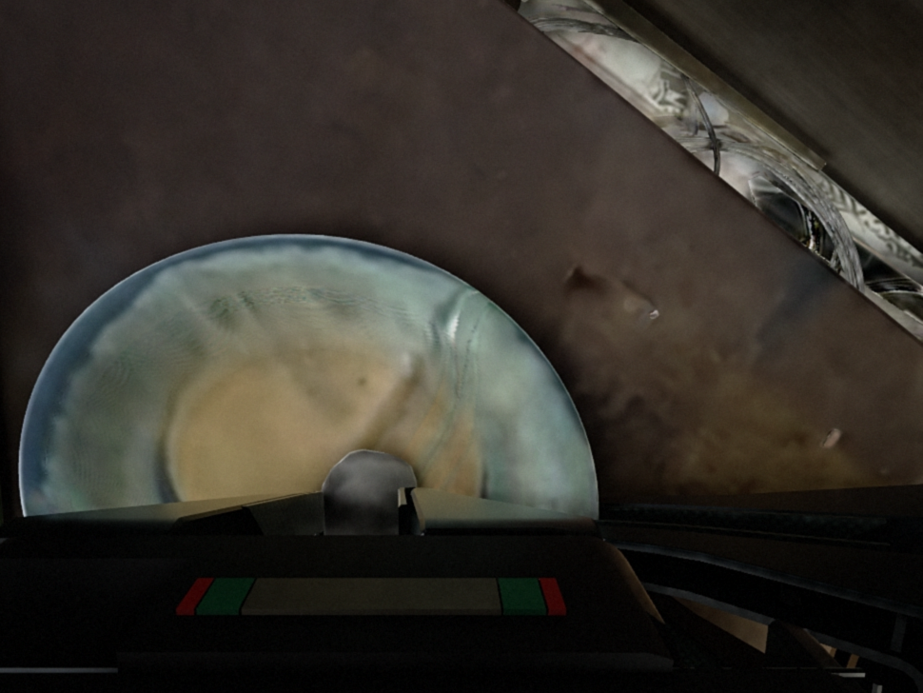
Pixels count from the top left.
Where does the grey wire coil located at (843, 246) sit, left or right, with respect to the gripper?
right

How far ahead of your fingertips is the grey wire coil located at (843, 246), counting only the way the gripper faces, in centimeters?
12.0

up or down in the picture so the gripper points at the grey wire coil located at (843, 246)
up

